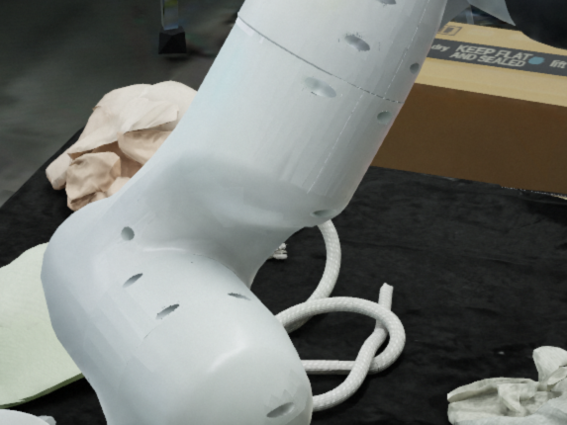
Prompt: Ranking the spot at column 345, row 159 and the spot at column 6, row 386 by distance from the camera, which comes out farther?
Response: the spot at column 6, row 386

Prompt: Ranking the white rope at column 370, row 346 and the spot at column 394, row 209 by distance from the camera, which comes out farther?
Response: the spot at column 394, row 209

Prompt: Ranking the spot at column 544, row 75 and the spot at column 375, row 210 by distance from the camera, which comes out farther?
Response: the spot at column 544, row 75

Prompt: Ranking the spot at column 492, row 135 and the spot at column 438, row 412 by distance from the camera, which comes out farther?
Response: the spot at column 492, row 135

